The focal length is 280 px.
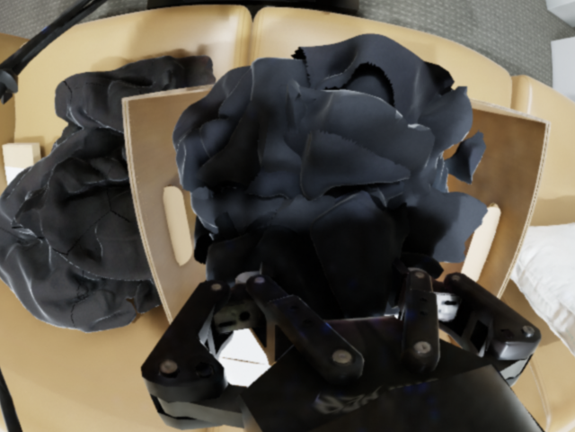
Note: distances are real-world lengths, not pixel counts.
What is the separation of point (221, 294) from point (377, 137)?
0.09 metres

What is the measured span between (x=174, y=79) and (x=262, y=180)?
0.967ft

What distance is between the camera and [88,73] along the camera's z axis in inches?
12.40

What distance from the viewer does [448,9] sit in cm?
77.1

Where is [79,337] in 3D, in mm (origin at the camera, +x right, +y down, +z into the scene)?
(-327, 193, 334)

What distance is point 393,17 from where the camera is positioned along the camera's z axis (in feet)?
2.60

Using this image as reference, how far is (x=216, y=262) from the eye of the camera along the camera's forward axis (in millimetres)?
143

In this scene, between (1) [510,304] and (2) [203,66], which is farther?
(1) [510,304]

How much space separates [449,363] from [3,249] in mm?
589

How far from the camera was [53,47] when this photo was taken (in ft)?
1.25

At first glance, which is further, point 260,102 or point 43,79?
point 43,79

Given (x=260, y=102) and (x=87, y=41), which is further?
(x=87, y=41)

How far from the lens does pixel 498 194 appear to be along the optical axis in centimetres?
26.3

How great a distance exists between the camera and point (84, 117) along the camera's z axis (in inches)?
12.48

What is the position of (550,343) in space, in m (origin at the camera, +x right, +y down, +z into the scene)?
(0.561, 0.270, 0.374)

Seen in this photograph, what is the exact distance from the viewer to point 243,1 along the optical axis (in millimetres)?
692

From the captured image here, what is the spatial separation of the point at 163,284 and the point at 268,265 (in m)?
0.21
